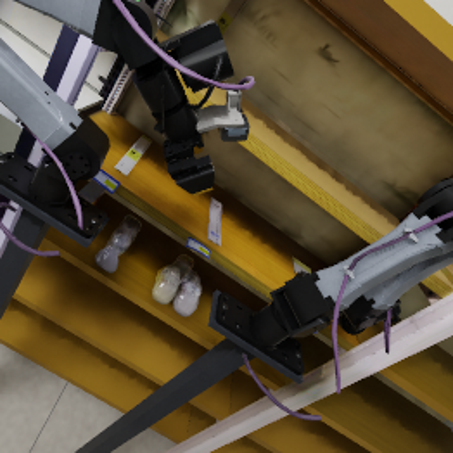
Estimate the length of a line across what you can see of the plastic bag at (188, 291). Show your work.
Real size ≈ 13.1 cm
Opposite edges: (181, 316), (195, 273)
Size in the image = √((195 - 181)² + (316 - 273)²) = 45 px
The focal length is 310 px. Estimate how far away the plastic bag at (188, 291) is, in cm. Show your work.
Distance = focal length · real size / size in the image = 310 · 13.1 / 45 = 90.2 cm
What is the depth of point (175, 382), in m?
0.708
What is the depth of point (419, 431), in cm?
117.0
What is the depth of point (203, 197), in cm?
87.8
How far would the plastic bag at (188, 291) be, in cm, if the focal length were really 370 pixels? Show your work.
Distance = focal length · real size / size in the image = 370 · 13.1 / 45 = 107.7 cm
